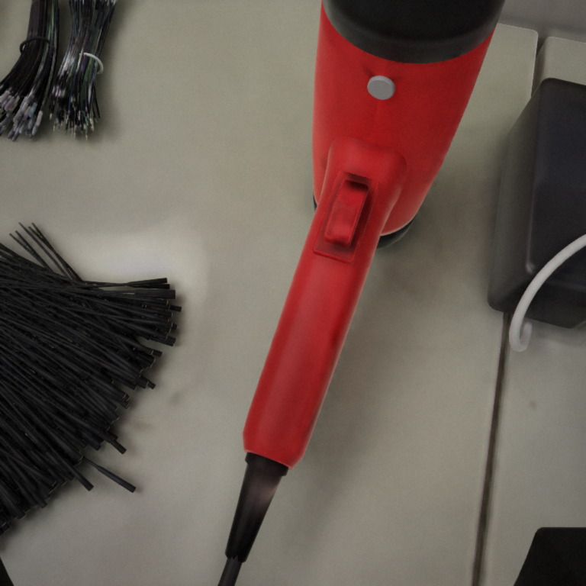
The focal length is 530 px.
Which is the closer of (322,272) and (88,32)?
(322,272)

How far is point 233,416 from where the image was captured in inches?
10.74

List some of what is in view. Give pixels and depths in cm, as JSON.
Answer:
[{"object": "red heat gun", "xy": [413, 83], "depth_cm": 18.6}, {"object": "black cord", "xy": [230, 573], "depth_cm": 21.0}]

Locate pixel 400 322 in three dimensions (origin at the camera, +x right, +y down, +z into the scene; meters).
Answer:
(0.060, 0.016, 0.293)

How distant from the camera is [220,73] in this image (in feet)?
1.194

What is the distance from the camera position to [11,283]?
0.290m

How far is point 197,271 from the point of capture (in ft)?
1.001

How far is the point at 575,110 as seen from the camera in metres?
0.292

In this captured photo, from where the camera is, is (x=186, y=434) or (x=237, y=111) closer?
(x=186, y=434)

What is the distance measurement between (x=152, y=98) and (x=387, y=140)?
207 mm

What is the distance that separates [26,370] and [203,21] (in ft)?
0.892

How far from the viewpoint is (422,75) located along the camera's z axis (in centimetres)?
18.3

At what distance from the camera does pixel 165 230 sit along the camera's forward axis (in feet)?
1.036

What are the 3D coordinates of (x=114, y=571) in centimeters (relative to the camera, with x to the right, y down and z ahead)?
(-8.3, 12.9, 24.5)

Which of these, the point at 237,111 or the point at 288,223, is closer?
the point at 288,223

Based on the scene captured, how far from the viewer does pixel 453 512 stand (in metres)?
0.255

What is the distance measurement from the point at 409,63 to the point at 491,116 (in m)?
0.198

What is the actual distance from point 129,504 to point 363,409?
12.5 centimetres
